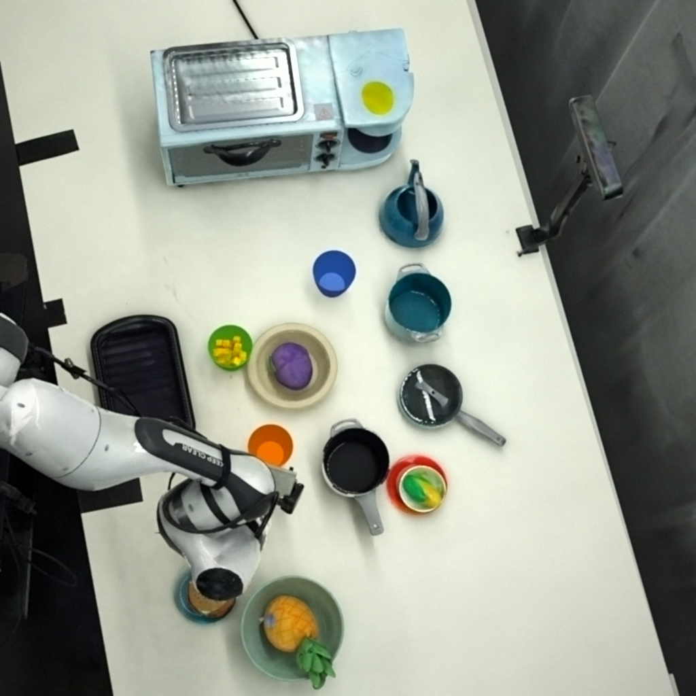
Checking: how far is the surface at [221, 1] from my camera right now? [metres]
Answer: 2.3 m
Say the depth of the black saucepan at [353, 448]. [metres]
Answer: 2.0 m
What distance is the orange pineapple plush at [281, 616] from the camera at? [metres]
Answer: 1.9 m
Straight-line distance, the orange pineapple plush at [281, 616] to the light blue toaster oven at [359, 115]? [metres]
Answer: 0.9 m
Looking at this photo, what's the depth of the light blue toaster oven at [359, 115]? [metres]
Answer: 2.0 m
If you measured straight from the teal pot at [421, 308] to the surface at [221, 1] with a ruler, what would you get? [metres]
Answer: 0.7 m
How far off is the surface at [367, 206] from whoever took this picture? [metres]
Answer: 2.2 m
